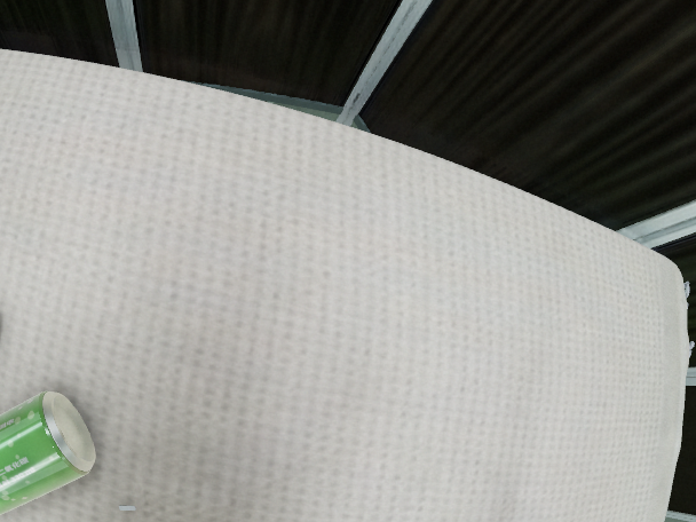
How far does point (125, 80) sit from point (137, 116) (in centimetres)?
3.8

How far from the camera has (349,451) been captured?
28.2 cm

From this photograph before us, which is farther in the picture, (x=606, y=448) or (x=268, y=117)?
(x=606, y=448)

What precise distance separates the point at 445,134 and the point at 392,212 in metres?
0.61

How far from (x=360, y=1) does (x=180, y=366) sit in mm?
750

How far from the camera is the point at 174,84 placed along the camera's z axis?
30.5 centimetres

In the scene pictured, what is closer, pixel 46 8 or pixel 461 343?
pixel 461 343

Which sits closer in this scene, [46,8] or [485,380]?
[485,380]

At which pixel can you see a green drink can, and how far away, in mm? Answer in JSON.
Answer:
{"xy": [65, 450], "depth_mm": 183}

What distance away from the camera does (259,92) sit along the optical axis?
3.381ft

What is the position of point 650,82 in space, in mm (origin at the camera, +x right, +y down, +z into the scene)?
(413, -239, 457)

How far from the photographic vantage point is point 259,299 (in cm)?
28.8

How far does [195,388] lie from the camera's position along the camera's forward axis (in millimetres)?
262

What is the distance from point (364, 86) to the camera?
985mm

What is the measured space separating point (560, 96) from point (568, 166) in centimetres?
11.9

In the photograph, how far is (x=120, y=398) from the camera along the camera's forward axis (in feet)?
0.80

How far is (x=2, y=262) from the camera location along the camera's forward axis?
0.777 feet

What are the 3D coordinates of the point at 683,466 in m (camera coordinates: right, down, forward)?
(1.020, 0.600, 0.930)
